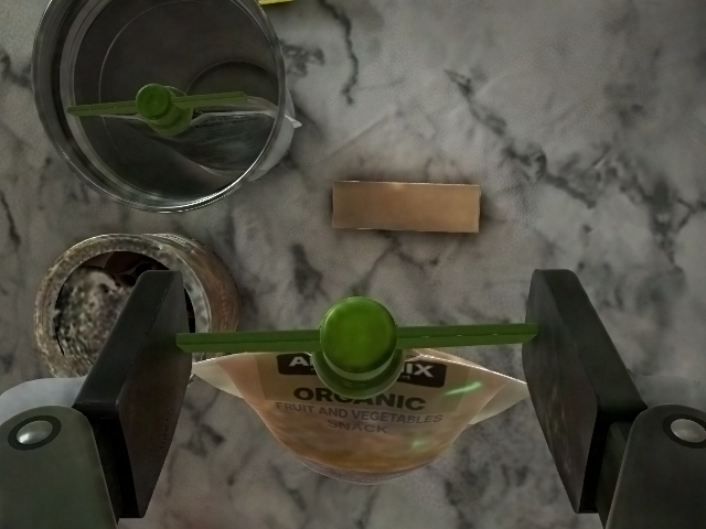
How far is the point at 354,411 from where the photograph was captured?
0.569 ft

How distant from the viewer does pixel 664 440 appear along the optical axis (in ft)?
0.264

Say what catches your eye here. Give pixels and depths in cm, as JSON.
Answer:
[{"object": "wooden block", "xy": [399, 202], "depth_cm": 36.2}]

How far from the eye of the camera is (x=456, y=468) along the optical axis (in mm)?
387

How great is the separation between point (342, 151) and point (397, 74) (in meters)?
0.050

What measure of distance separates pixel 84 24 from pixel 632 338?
30.4 cm

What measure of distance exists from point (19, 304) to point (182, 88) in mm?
155

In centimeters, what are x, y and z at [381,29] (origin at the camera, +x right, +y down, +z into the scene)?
(1.5, -12.4, 37.0)

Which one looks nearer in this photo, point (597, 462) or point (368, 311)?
point (597, 462)

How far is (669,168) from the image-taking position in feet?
1.195

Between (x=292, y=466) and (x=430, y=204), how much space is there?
16.6 centimetres

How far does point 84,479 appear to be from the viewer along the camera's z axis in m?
0.075

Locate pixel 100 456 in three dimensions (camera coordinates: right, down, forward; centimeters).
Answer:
(-3.2, 2.4, 8.8)

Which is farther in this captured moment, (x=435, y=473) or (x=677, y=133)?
(x=435, y=473)

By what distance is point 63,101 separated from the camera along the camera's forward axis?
0.277 metres

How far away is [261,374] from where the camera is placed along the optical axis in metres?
0.160

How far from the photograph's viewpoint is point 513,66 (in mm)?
366

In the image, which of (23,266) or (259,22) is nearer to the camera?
(259,22)
